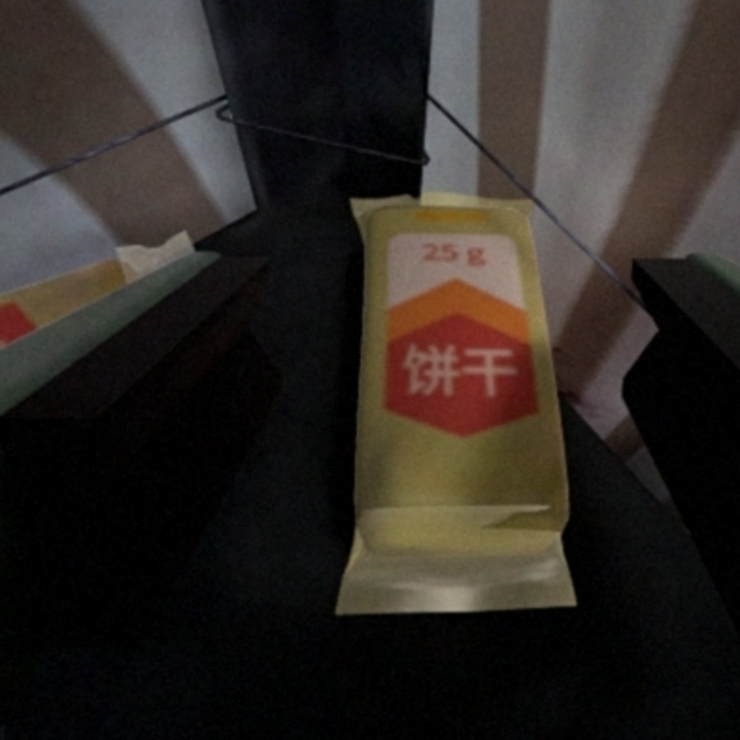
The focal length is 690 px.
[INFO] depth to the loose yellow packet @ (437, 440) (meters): 0.121
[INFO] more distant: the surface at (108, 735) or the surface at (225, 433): surface at (108, 735)
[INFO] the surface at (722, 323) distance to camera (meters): 0.066
